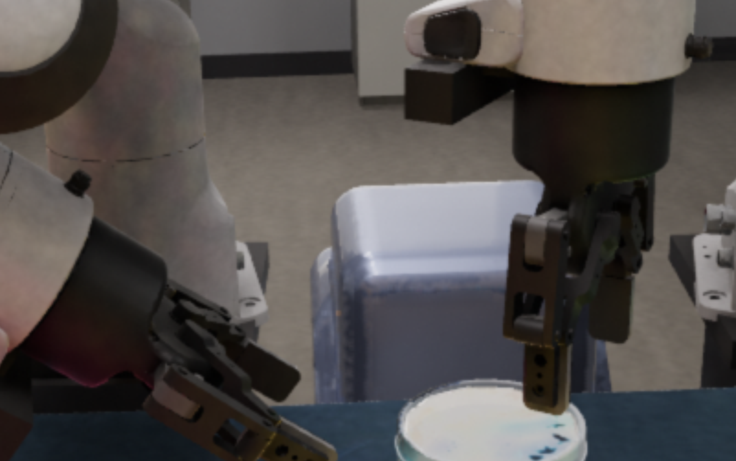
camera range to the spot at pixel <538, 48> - 621 millimeters
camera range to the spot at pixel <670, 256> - 1136 millimeters
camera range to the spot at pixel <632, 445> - 855 millimeters
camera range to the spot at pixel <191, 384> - 627 millimeters
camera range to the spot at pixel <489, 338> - 1088 millimeters
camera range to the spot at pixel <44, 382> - 949 millimeters
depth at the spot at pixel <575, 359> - 1100 millimeters
